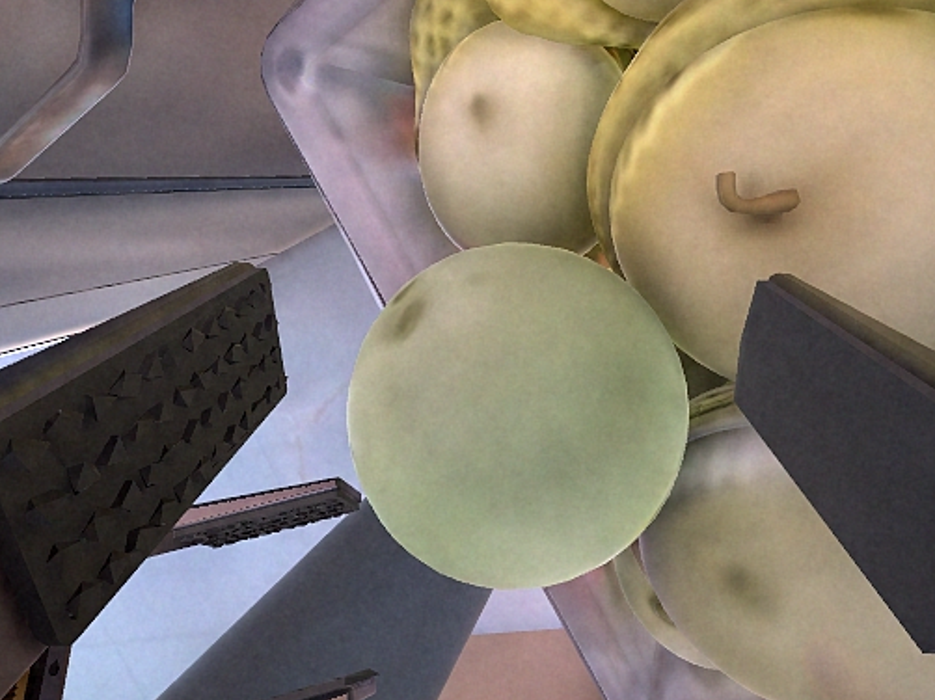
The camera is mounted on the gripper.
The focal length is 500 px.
Quick one: gripper-relative move to the pale green melon at (494, 419), all three components? No need to be exact.
Left by 0 inches, then down by 1 inch, then forward by 0 inches.

how far point (557, 336) from gripper fingers
No need to be exact.
1 inch.

